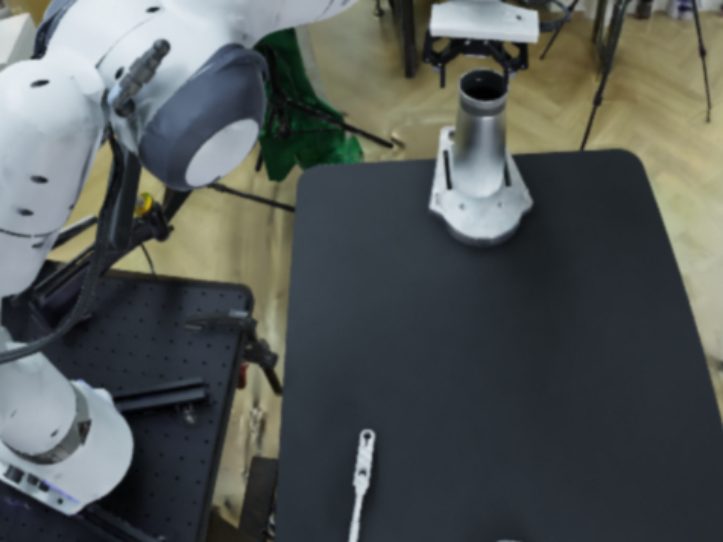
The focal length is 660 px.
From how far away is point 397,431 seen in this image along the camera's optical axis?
97.0 centimetres

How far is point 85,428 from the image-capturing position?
28.64 inches

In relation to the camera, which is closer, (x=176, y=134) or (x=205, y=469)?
(x=176, y=134)

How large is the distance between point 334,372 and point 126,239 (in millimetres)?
382

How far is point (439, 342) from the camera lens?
1046 millimetres

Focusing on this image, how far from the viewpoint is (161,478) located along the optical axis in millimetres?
845

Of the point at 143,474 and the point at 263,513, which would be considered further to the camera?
the point at 263,513

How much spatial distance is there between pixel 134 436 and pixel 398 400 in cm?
39.5

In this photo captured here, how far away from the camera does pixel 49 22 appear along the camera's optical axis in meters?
0.444

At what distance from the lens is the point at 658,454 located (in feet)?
2.967

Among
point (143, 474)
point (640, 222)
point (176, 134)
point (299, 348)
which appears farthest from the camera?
point (640, 222)

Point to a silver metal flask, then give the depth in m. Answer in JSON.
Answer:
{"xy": [488, 163], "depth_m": 1.092}

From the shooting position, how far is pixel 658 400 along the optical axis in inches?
37.48

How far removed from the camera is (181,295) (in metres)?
1.018

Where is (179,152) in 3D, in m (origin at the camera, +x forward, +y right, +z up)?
(0.436, -0.125, 0.080)

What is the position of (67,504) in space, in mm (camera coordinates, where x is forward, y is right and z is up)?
(772, -377, -318)

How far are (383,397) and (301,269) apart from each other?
0.278 metres

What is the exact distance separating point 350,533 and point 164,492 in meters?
0.262
